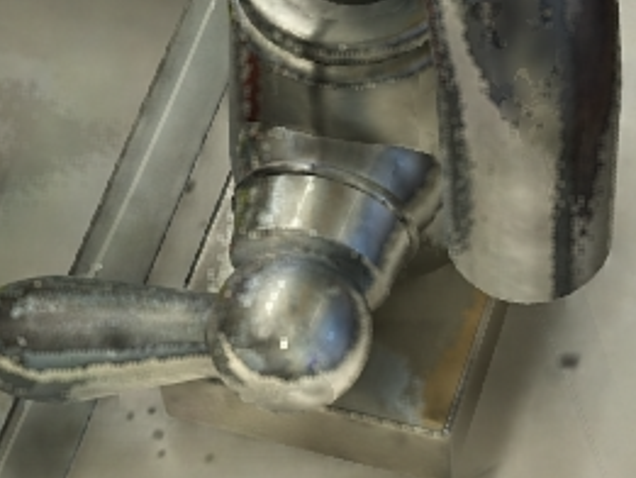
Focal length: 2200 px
**Question:** Identify the one closer to the camera: the point at (456, 86) or the point at (45, 467).
A) the point at (45, 467)
B) the point at (456, 86)
**Answer:** B)

**Question:** Please identify which of the tap lever located at (69, 340) and the point at (564, 96) is nearest the camera.
A) the tap lever located at (69, 340)
B) the point at (564, 96)
**Answer:** B)

**Question:** For this image, determine the depth of the faucet located at (542, 145).
A) 215 millimetres
B) 138 millimetres
**Answer:** A)

**Question:** The tap lever located at (69, 340) is how far from the faucet located at (542, 145)?
A) 245 millimetres
B) 423 millimetres
C) 733 millimetres
D) 141 millimetres
**Answer:** D)

**Question:** Tell me how far into the scene the point at (118, 301) sits, measured from the camera.
A) 1173 millimetres
B) 340 millimetres
C) 2180 millimetres
D) 631 millimetres
**Answer:** B)

**Question:** Which is nearer in depth, the point at (271, 432) or the point at (15, 174)?
A) the point at (271, 432)
B) the point at (15, 174)
**Answer:** A)

**Question:** For this image, determine the depth of the point at (581, 69).
A) 396 millimetres
B) 748 millimetres
C) 210 millimetres
**Answer:** C)

**Question:** how far away is the point at (581, 69) from the point at (564, 96)
(Unit: millimeters)
**Answer:** 3 millimetres.

